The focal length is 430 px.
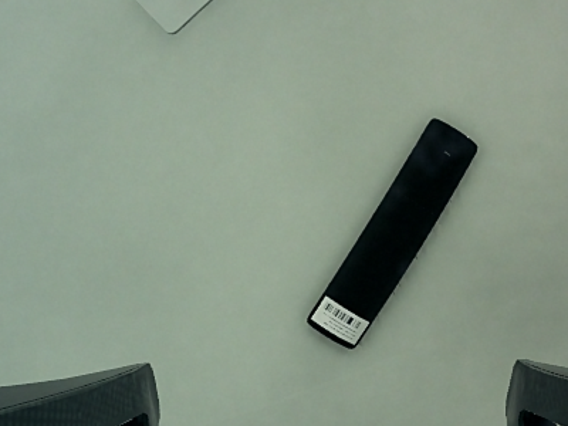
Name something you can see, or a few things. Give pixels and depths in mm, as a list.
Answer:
- black remote control (394, 227): 244 mm

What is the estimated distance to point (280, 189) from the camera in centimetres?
26.7

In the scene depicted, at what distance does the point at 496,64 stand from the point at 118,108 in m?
0.261

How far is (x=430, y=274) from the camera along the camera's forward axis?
254mm

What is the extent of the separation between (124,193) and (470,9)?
0.884ft

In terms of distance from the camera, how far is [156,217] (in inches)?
10.95

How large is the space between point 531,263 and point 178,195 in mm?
236

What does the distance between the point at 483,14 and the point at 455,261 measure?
0.554ft

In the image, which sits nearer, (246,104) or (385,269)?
(385,269)

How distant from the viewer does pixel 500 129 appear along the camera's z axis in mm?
247

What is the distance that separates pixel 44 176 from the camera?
0.292 metres

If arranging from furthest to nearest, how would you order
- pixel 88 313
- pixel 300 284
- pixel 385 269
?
pixel 88 313 → pixel 300 284 → pixel 385 269

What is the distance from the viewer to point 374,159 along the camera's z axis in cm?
25.9

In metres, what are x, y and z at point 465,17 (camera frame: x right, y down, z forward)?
(0.121, -0.132, 0.250)

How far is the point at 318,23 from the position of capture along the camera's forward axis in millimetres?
264

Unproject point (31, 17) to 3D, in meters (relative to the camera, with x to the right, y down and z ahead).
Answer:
(-0.219, -0.163, 0.297)

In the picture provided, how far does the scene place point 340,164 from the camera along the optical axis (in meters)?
0.262
